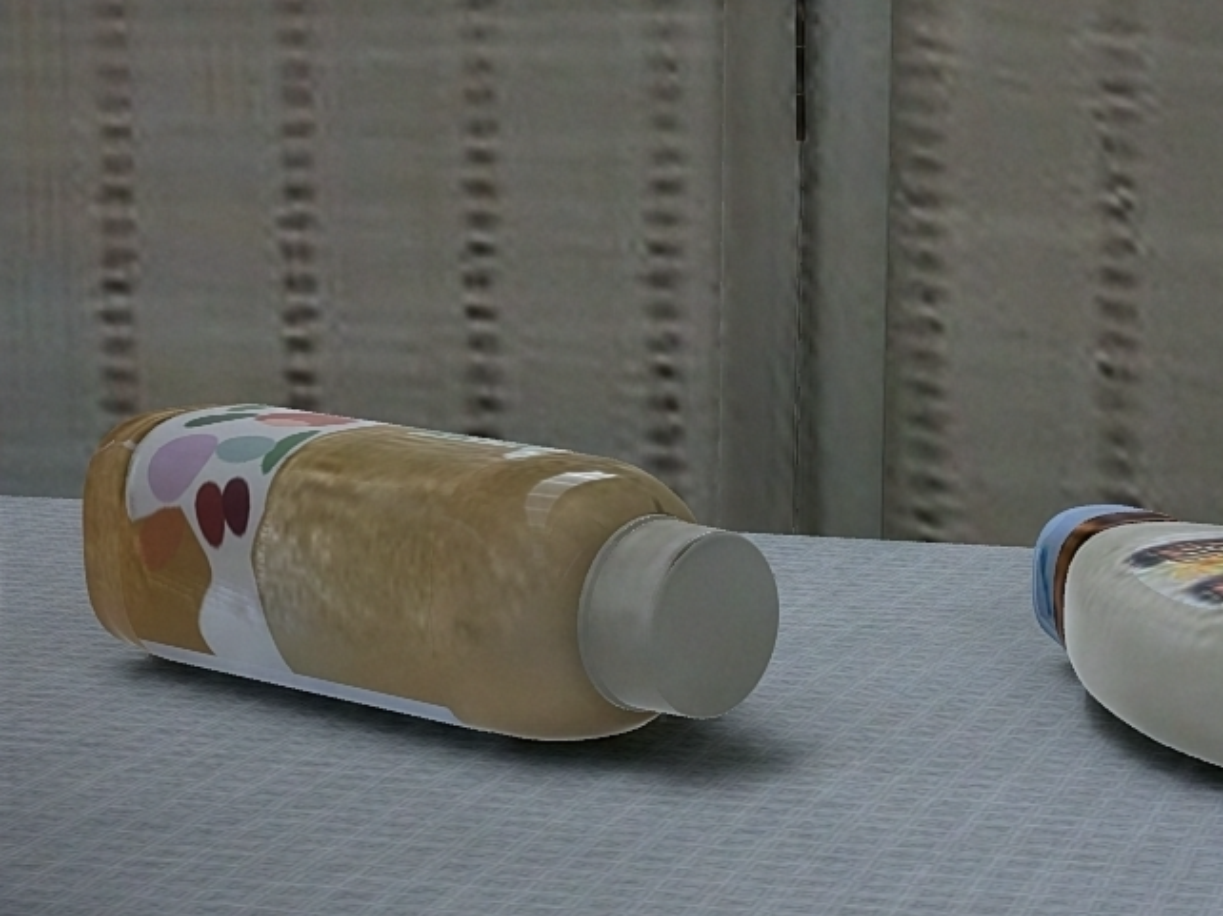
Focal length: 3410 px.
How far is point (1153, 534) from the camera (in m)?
0.770
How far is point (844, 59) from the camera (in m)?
1.114
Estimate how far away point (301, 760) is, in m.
0.721
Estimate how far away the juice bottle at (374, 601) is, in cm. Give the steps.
Actual size ≈ 6.4 cm
Endpoints: (357, 702), (404, 427)
Size in the image = sqrt((404 - 357)^2 + (702 - 427)^2) = 279 px
Depth = focal length * actual size / size in the image = 3410 * 6.4 / 279 = 78.2 cm
